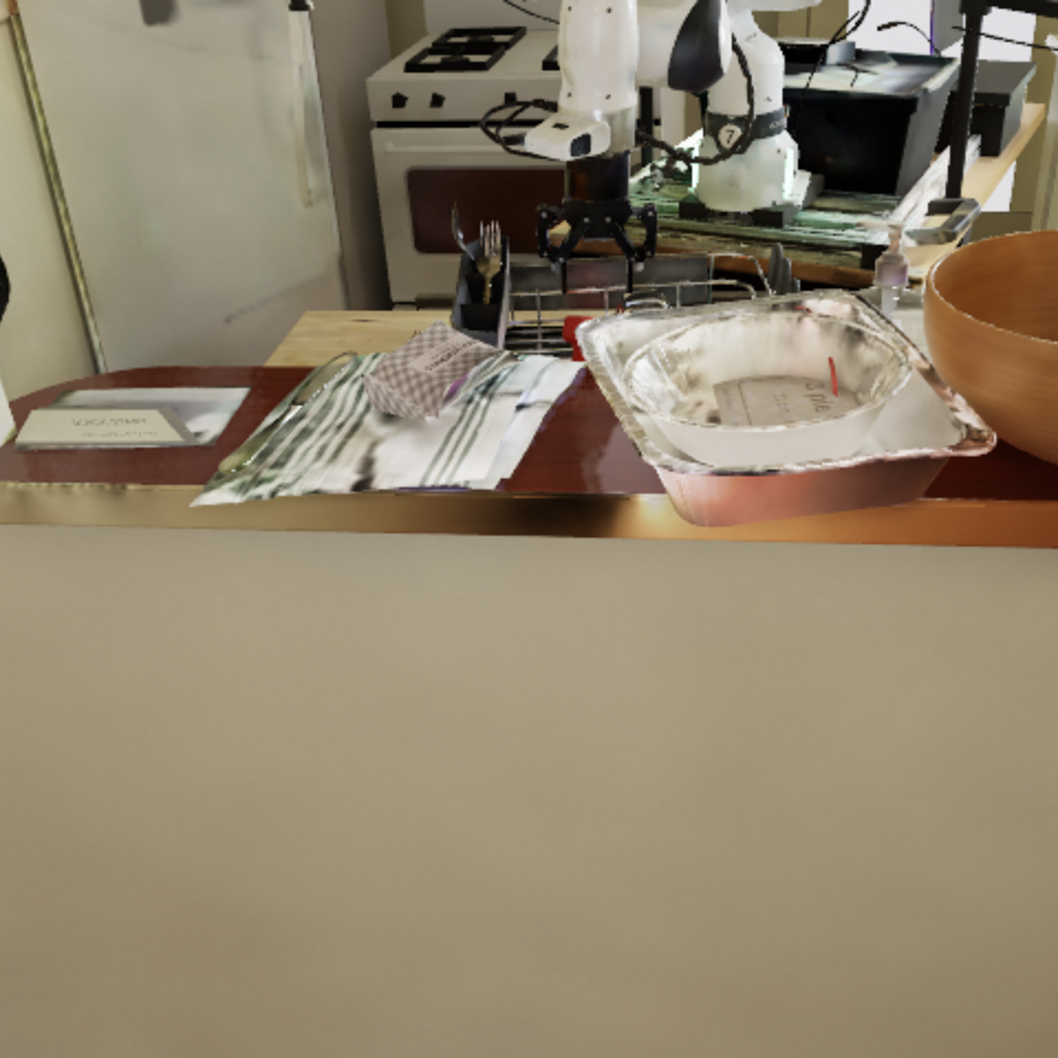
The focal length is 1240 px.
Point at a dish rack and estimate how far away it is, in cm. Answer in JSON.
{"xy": [657, 281], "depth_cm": 156.0}
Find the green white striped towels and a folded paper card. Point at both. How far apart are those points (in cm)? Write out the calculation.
Green white striped towels: pixel (494, 424), depth ≈ 105.7 cm
Folded paper card: pixel (98, 424), depth ≈ 111.3 cm
Difference across the image ≈ 35.7 cm
Depth difference = 111.3 - 105.7 = 5.6 cm
Total distance = √(difference across the image² + depth difference²) = √(35.7² + 5.6²) = 36.1 cm
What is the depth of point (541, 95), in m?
3.109
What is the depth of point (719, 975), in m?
1.303
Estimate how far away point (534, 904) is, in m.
1.281
